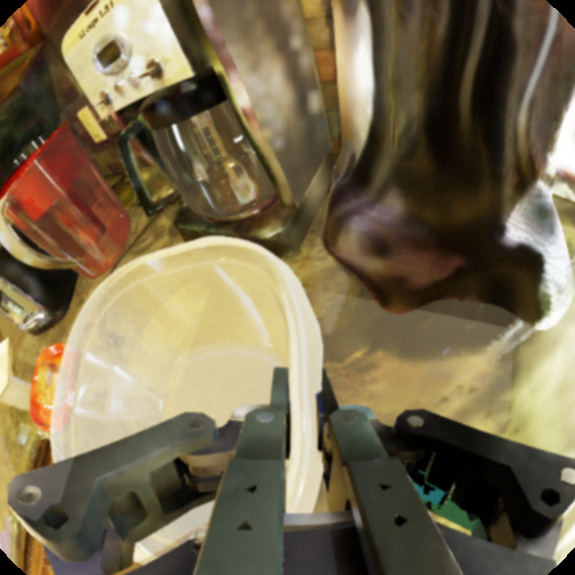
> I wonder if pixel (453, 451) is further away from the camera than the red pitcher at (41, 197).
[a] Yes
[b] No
b
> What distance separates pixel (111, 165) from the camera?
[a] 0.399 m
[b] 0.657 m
b
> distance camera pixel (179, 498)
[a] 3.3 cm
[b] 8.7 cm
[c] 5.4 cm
c
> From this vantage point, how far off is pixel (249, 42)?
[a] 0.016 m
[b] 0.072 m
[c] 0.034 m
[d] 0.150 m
d
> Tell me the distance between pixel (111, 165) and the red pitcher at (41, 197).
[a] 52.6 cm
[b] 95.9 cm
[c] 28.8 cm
a
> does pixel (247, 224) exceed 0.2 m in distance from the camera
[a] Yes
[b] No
a
